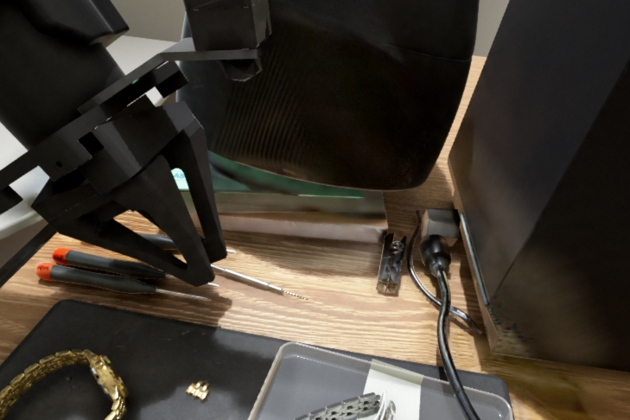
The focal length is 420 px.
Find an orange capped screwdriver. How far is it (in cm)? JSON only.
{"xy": [54, 270], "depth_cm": 26.2}
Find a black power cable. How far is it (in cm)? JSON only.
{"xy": [435, 258], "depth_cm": 29.6}
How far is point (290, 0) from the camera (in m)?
0.23
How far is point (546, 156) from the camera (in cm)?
19.7
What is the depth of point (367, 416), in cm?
21.0
